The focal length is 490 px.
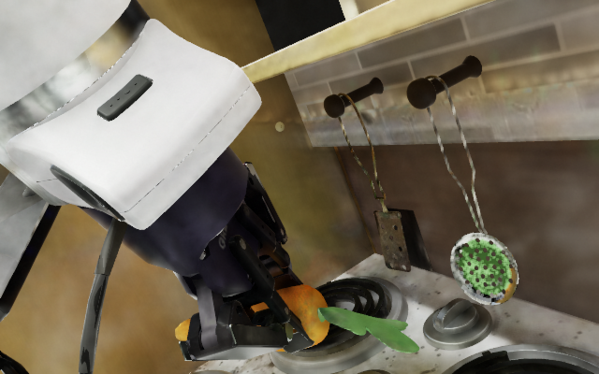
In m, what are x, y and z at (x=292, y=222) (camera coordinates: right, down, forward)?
(-0.007, 0.038, 0.513)

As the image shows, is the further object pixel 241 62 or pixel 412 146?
pixel 241 62

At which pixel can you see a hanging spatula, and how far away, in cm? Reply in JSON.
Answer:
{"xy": [398, 240], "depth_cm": 38.6}

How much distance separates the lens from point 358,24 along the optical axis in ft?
0.490

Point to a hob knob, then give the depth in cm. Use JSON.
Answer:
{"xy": [455, 321], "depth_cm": 37.4}

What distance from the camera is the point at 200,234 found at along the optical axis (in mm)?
228

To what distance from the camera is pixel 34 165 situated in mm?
177

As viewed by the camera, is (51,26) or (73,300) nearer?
(51,26)

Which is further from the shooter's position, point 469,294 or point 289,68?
point 469,294

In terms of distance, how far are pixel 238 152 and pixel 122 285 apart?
0.536ft

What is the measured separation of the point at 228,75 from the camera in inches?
6.43

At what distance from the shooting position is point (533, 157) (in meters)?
0.315

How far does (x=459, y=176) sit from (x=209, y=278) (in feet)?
0.752

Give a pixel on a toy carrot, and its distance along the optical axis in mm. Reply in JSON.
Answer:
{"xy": [316, 318], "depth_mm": 313}

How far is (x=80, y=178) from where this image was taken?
152 millimetres

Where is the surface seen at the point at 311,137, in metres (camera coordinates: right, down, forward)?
(0.012, -0.052, 0.511)

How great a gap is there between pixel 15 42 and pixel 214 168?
0.309 feet

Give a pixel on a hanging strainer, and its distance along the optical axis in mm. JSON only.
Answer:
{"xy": [455, 258], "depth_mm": 323}

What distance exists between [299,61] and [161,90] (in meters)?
0.055

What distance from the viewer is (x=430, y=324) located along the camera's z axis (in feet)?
1.286

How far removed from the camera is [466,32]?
28.5cm
